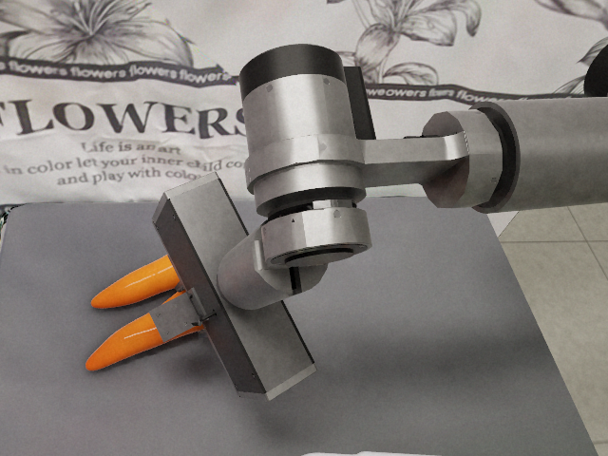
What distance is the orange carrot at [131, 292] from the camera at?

~0.547 meters.

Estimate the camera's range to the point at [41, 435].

~0.474 meters.

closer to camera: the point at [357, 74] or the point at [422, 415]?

The point at [357, 74].

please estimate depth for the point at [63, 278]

~0.567 meters.

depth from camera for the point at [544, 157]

~0.272 meters.

